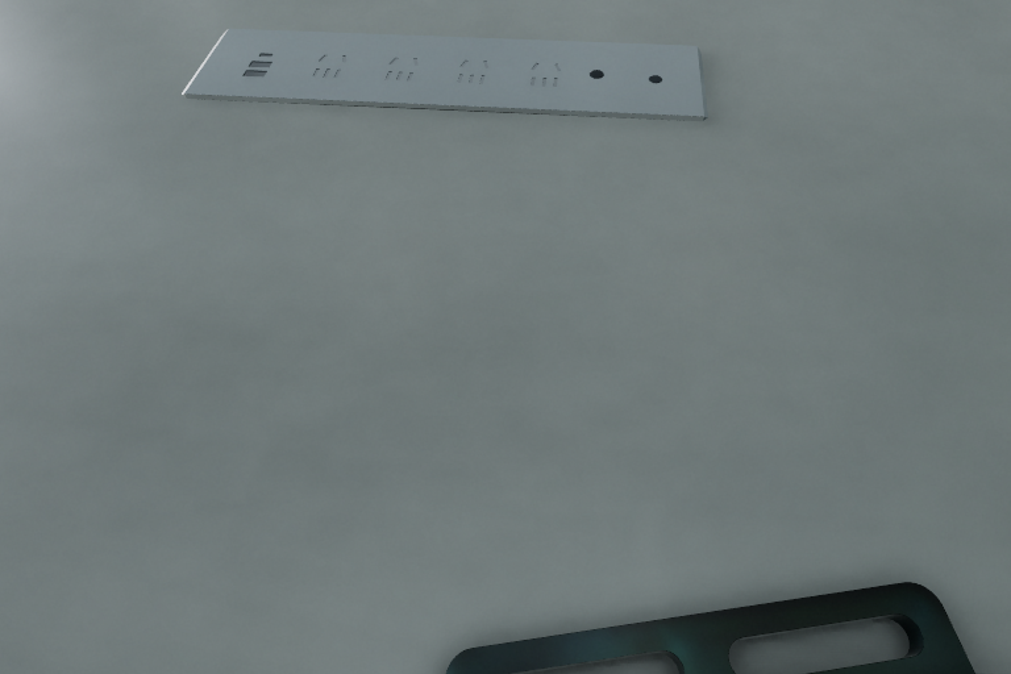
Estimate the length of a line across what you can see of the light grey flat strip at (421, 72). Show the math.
Actual size: about 29.4 cm
Opposite edges: (201, 65), (703, 83)
Size in the image = sqrt((703 - 201)^2 + (83 - 65)^2) = 502 px
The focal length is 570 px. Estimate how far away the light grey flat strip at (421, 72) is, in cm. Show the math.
Distance from the camera = focal length * actual size / size in the image = 570 * 29.4 / 502 = 33.4 cm
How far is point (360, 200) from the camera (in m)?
0.28
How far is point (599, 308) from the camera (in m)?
0.24
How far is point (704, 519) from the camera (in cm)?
19.6
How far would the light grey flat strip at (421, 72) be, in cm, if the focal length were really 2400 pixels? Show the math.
Distance from the camera = focal length * actual size / size in the image = 2400 * 29.4 / 502 = 140.6 cm
